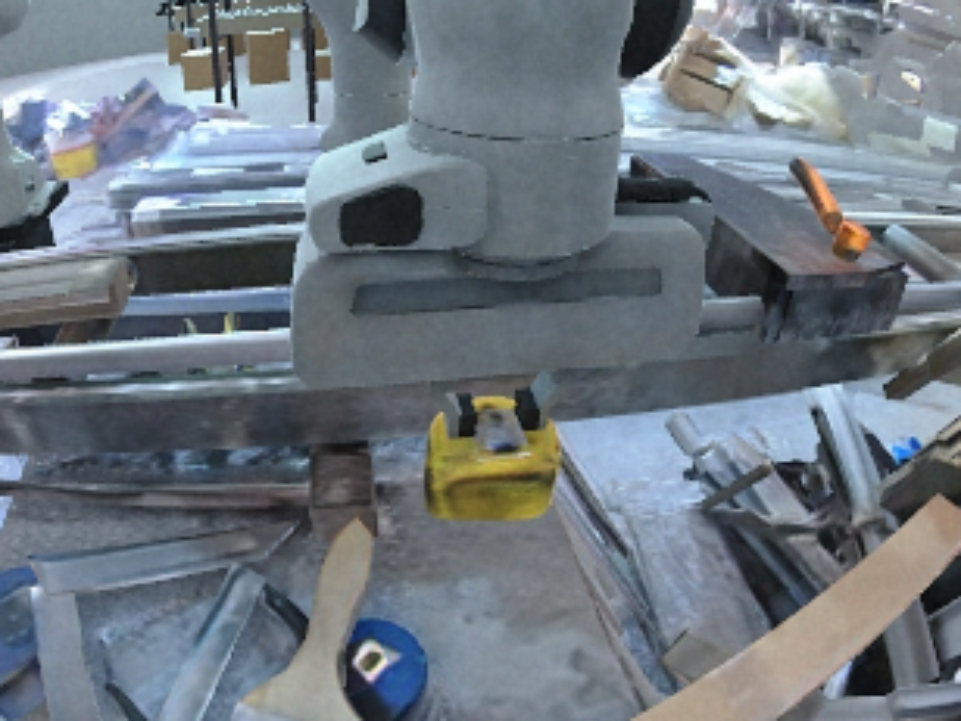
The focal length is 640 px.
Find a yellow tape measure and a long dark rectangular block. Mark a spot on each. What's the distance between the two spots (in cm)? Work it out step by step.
Yellow tape measure: pixel (472, 491), depth ≈ 30.2 cm
Long dark rectangular block: pixel (778, 238), depth ≈ 42.9 cm
Gap across the image ≈ 28.5 cm
Depth gap = 42.9 − 30.2 = 12.7 cm
Straight-line distance = √(gap across the image² + depth gap²) = √(28.5² + 12.7²) = 31.2 cm
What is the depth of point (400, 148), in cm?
24.8
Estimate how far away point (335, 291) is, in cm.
25.9
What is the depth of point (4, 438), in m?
0.380
